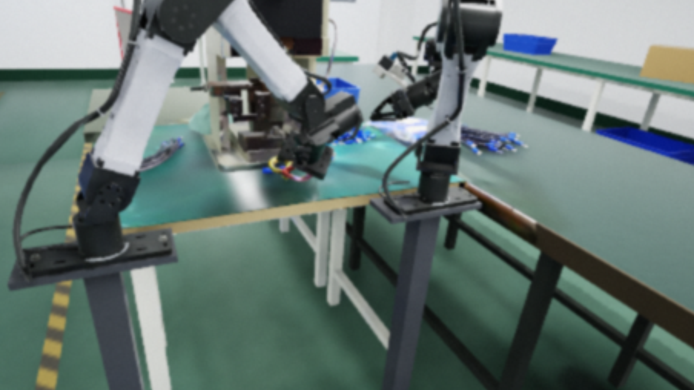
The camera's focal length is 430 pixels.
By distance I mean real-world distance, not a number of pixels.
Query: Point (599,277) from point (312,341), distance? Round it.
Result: Approximately 110 centimetres.
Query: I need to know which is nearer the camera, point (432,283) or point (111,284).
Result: Point (111,284).
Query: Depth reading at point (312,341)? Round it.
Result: Approximately 161 centimetres.
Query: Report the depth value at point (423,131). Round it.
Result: Approximately 133 centimetres.
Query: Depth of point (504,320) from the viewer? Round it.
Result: Approximately 181 centimetres.
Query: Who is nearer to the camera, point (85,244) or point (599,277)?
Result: Point (85,244).
